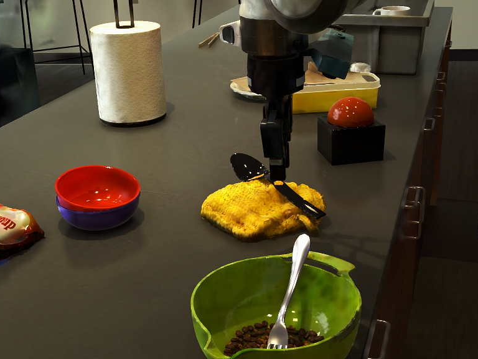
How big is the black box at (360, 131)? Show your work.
Real size ≈ 13.7 cm
Opposite edges: (317, 131), (385, 131)
Size in pixels = 385 - 317 = 68 px
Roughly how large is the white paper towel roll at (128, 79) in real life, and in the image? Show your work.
Real size ≈ 24.3 cm
Opposite edges: (124, 21), (132, 122)
Size in pixels = √((132 - 124)² + (122 - 21)²) = 101 px
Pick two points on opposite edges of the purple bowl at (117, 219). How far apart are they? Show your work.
Real size ≈ 12.1 cm
Opposite edges: (60, 213), (136, 210)
Size in pixels = √((136 - 60)² + (213 - 210)²) = 76 px
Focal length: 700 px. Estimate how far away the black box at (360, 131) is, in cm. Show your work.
Distance from the camera = focal length × real size / size in pixels = 700 × 13.7 / 68 = 141.0 cm
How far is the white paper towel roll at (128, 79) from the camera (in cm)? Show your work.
Distance from the camera = focal length × real size / size in pixels = 700 × 24.3 / 101 = 168.4 cm
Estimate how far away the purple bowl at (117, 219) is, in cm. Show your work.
Distance from the camera = focal length × real size / size in pixels = 700 × 12.1 / 76 = 111.4 cm
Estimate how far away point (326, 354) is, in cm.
69.3
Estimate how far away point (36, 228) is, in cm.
110.0
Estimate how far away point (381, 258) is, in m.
1.010
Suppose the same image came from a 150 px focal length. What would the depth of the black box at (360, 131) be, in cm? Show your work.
Distance from the camera = focal length × real size / size in pixels = 150 × 13.7 / 68 = 30.2 cm
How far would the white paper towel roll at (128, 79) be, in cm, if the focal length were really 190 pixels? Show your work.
Distance from the camera = focal length × real size / size in pixels = 190 × 24.3 / 101 = 45.7 cm
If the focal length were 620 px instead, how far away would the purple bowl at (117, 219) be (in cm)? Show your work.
Distance from the camera = focal length × real size / size in pixels = 620 × 12.1 / 76 = 98.7 cm
